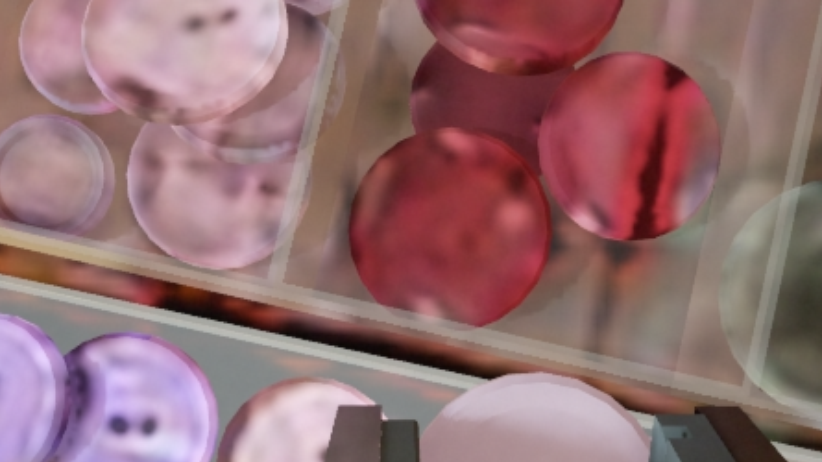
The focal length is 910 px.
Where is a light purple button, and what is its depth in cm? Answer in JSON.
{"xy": [141, 389], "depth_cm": 11.4}
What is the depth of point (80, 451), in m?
0.114
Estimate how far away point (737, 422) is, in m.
0.072
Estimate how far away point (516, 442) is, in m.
0.076
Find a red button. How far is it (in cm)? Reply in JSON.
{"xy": [462, 250], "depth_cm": 11.3}
